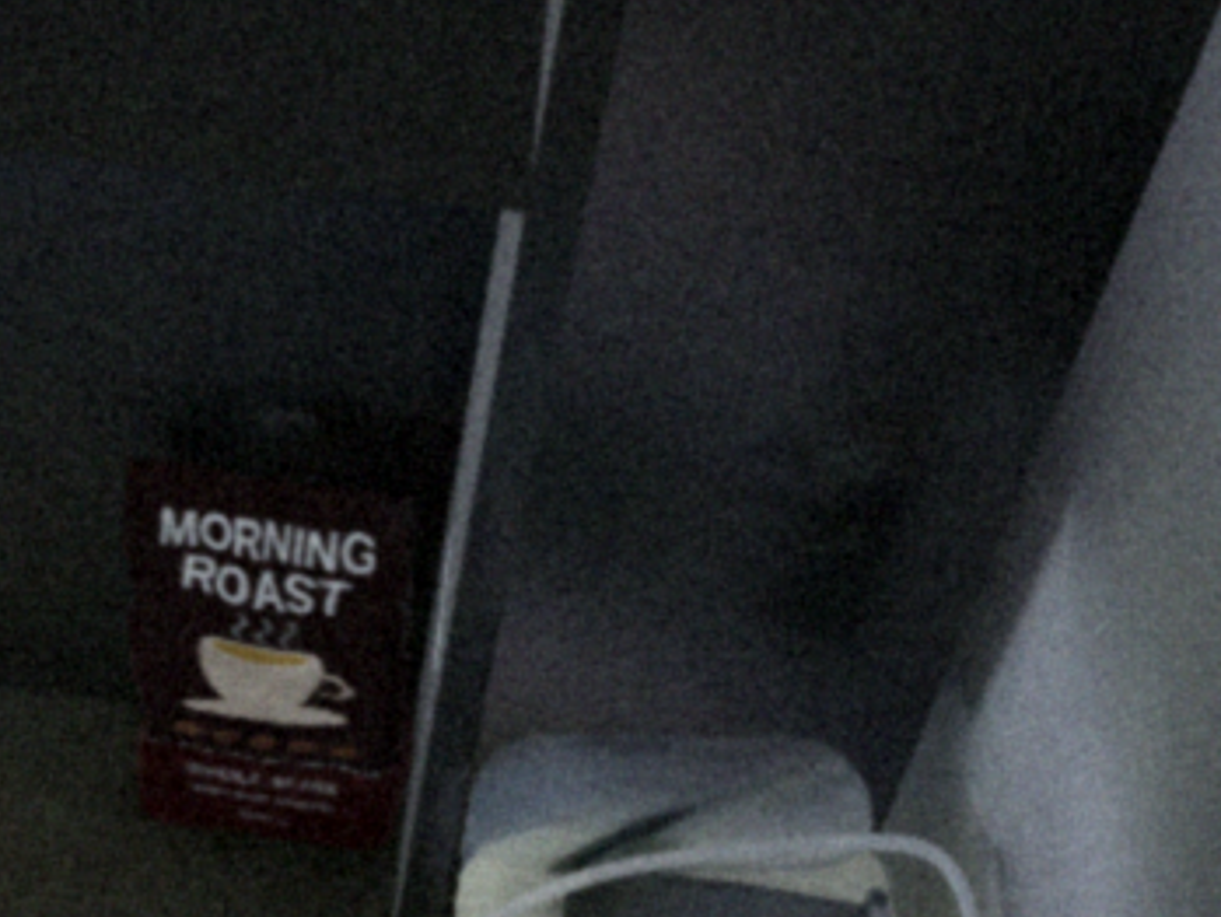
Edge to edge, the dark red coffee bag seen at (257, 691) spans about 0.13 m.
